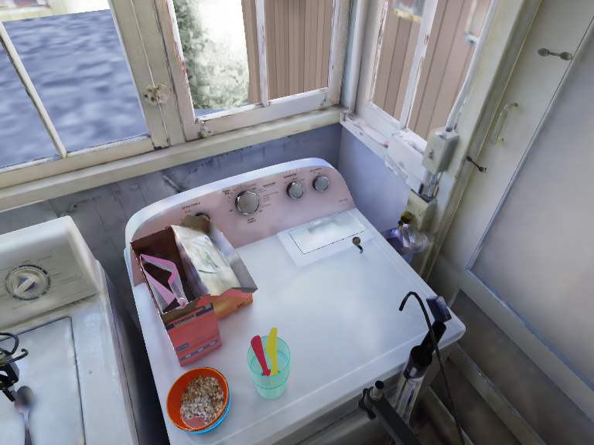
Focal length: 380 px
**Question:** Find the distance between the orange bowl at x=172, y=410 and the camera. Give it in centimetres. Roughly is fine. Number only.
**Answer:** 75

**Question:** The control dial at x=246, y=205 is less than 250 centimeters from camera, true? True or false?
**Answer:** true

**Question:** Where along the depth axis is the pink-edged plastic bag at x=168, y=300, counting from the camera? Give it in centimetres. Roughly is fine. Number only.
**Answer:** 74

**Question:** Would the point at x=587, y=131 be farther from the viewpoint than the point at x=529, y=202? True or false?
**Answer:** false

